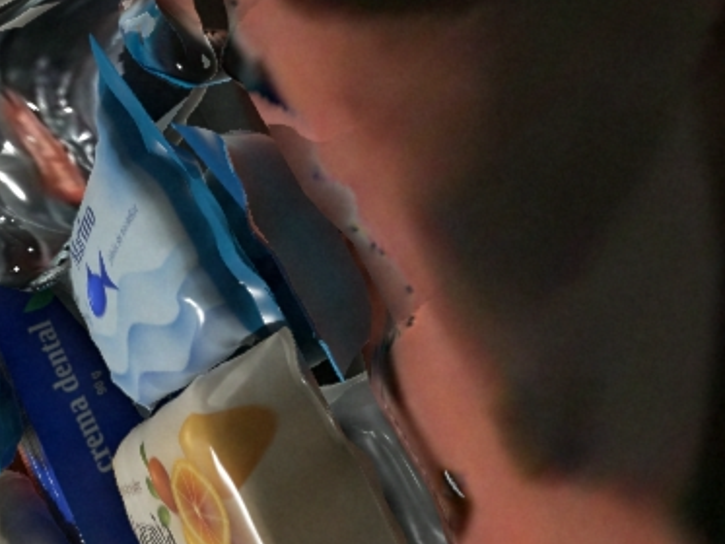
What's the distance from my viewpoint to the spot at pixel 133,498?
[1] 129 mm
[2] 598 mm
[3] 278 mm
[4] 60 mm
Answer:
[1] 129 mm
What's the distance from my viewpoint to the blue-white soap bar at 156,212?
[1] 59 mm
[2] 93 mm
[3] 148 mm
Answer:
[2] 93 mm
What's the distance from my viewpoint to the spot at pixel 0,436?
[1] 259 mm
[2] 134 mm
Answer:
[2] 134 mm
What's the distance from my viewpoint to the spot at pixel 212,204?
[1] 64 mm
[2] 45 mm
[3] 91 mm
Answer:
[3] 91 mm
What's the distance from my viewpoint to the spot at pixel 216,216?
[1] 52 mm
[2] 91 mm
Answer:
[2] 91 mm
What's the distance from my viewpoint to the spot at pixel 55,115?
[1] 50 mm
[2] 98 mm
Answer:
[2] 98 mm
